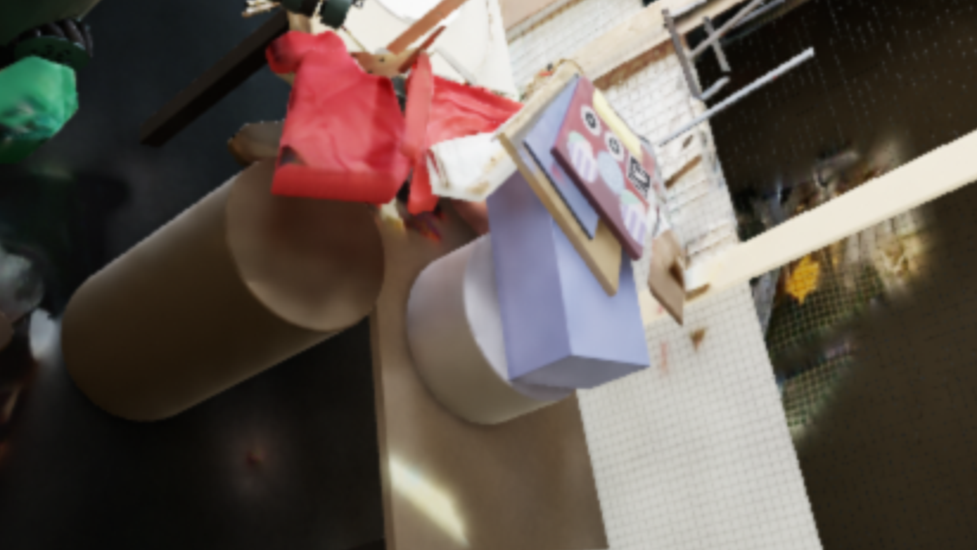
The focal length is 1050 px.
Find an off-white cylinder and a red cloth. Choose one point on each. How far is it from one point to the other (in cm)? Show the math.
Off-white cylinder: pixel (463, 299), depth ≈ 180.3 cm
Red cloth: pixel (335, 112), depth ≈ 171.7 cm
Offset in the image plane ≈ 37.3 cm
Depth offset = 180.3 - 171.7 = 8.6 cm
Distance = √(offset in the image plane² + depth offset²) = √(37.3² + 8.6²) = 38.3 cm
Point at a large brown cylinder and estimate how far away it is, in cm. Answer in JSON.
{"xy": [209, 271], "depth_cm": 166.0}
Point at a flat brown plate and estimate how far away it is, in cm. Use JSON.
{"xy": [368, 62], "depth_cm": 184.6}
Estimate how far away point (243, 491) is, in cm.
210.6
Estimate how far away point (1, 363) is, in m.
1.86
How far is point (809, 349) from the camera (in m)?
2.10
